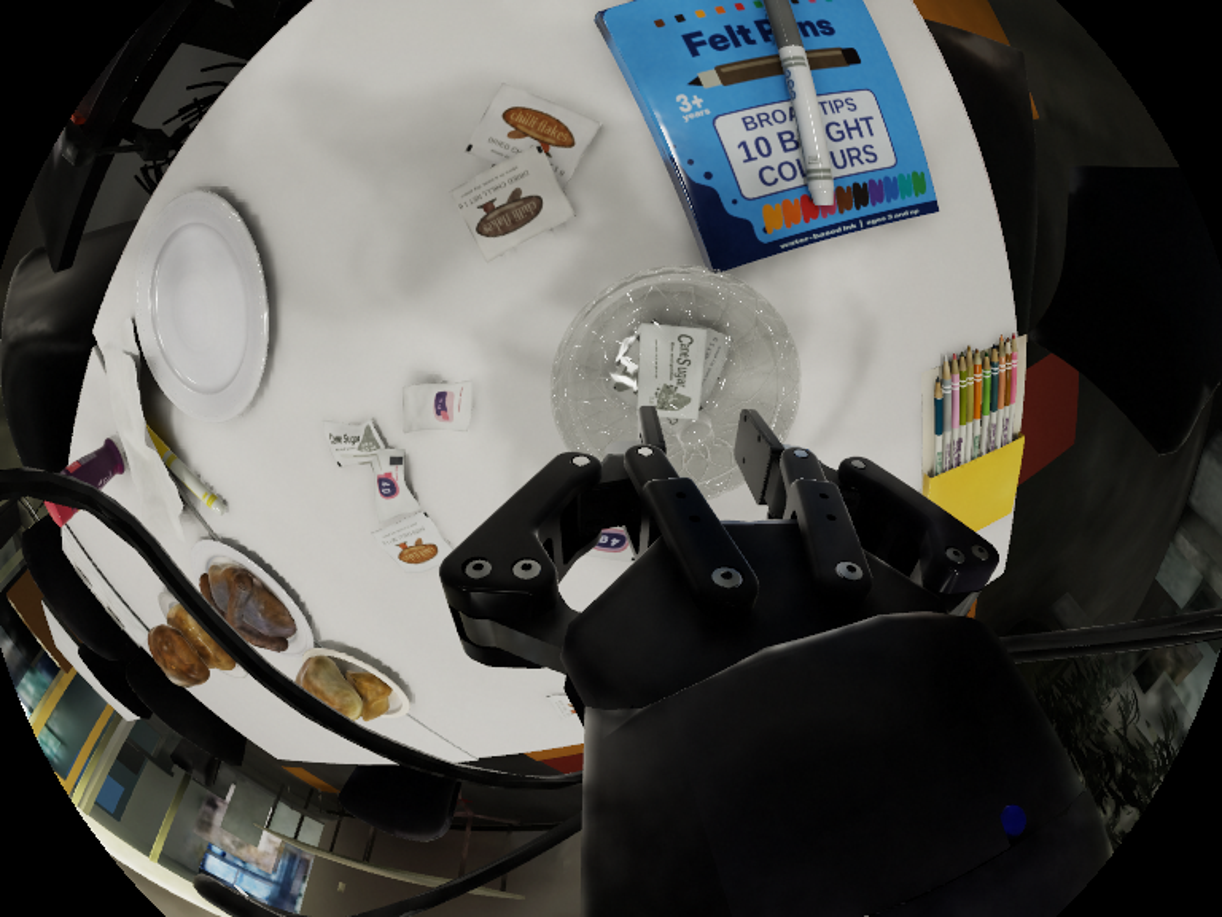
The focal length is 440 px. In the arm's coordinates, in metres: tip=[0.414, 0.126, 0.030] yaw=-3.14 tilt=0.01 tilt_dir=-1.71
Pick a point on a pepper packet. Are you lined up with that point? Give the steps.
Pepper packet: at (511, 131)
Spot straight below the gripper: (688, 410)
Error right in the picture ≈ -0.092 m
Error up in the picture ≈ 0.135 m
Picture right, in the arm's axes = (cos(yaw), sin(yaw)) = (cos(-3.14), sin(-3.14)) = (-1.000, -0.002)
Picture up, in the arm's axes = (-sin(yaw), cos(yaw)) = (0.002, -1.000)
Move = error right × picture right + error up × picture up = -0.092 × (-1.000, -0.002) + 0.135 × (0.002, -1.000) = (0.092, -0.135) m
Goal = tip + move = (0.414, 0.126) + (0.092, -0.135) = (0.506, -0.009) m
Distance to move = √(0.092² + (-0.135)²) = 0.163 m
Lined up (within 0.02 m)? 0.163 ≥ 0.02, so no
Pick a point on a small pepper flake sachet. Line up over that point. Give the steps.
Small pepper flake sachet: at (420, 537)
Spot straight below the gripper: (688, 410)
Error right in the picture ≈ -0.179 m
Error up in the picture ≈ -0.140 m
Picture right, in the arm's axes = (cos(yaw), sin(yaw)) = (cos(-3.14), sin(-3.14)) = (-1.000, -0.002)
Picture up, in the arm's axes = (-sin(yaw), cos(yaw)) = (0.002, -1.000)
Move = error right × picture right + error up × picture up = -0.179 × (-1.000, -0.002) + (-0.140) × (0.002, -1.000) = (0.179, 0.140) m
Goal = tip + move = (0.414, 0.126) + (0.179, 0.140) = (0.593, 0.266) m
Distance to move = √(0.179² + 0.140²) = 0.227 m
Already lined up (within 0.02 m)? 0.227 ≥ 0.02, so no
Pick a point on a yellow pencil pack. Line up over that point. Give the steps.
Yellow pencil pack: at (990, 491)
Spot straight below the gripper: (688, 410)
Error right in the picture ≈ 0.311 m
Error up in the picture ≈ -0.085 m
Picture right, in the arm's axes = (cos(yaw), sin(yaw)) = (cos(-3.14), sin(-3.14)) = (-1.000, -0.002)
Picture up, in the arm's axes = (-sin(yaw), cos(yaw)) = (0.002, -1.000)
Move = error right × picture right + error up × picture up = 0.311 × (-1.000, -0.002) + (-0.085) × (0.002, -1.000) = (-0.311, 0.084) m
Goal = tip + move = (0.414, 0.126) + (-0.311, 0.084) = (0.103, 0.210) m
Distance to move = √((-0.311)² + 0.084²) = 0.322 m
Already lined up (within 0.02 m)? 0.322 ≥ 0.02, so no
